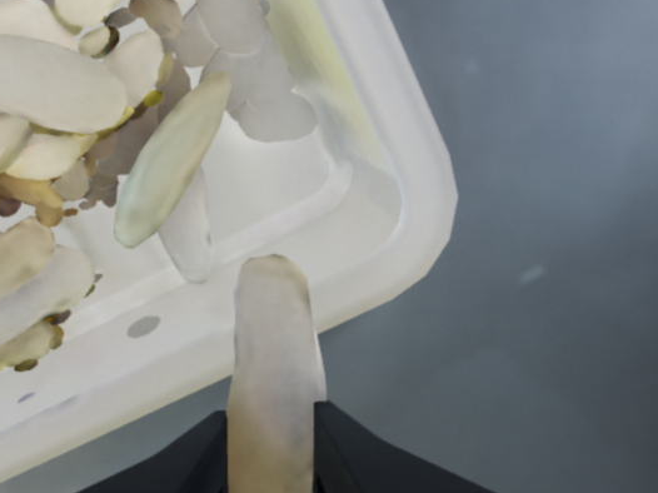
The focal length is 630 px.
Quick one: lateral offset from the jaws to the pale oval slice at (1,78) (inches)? 2.2 inches left
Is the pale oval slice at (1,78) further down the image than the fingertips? no
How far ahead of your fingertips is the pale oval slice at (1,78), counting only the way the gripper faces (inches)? 1.1 inches
